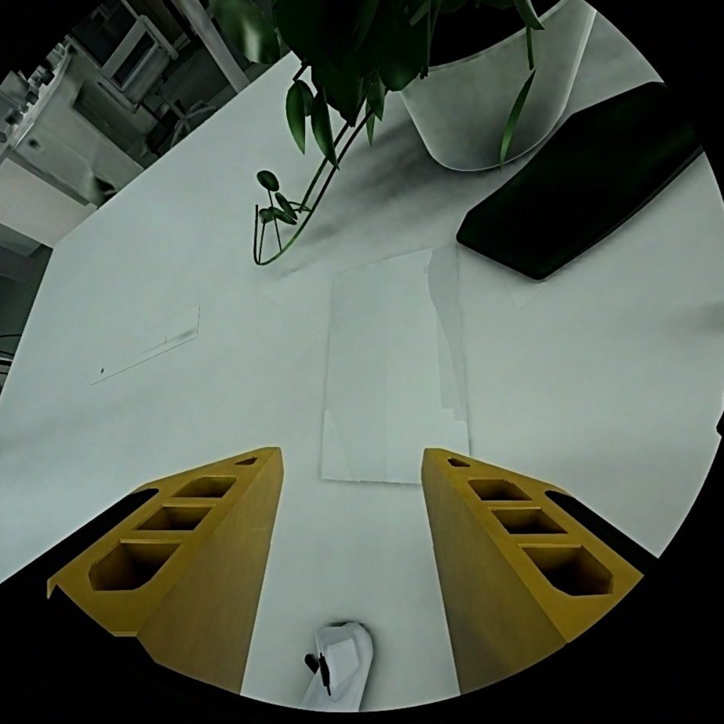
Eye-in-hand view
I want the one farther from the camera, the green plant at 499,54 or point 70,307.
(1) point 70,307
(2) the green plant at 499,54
1

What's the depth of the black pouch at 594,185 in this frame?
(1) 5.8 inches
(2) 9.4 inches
2

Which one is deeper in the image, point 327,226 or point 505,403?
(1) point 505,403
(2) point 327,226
2

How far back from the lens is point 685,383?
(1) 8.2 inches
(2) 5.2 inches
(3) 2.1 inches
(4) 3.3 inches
1

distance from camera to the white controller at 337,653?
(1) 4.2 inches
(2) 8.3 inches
2

